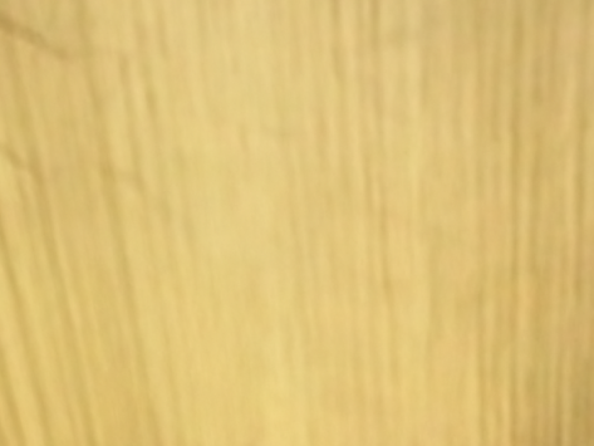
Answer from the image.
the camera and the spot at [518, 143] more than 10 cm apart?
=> yes
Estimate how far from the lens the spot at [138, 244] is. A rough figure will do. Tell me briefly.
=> Its depth is about 24 cm.
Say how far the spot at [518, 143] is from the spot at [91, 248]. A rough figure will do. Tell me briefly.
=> About 8 cm, straight-line.
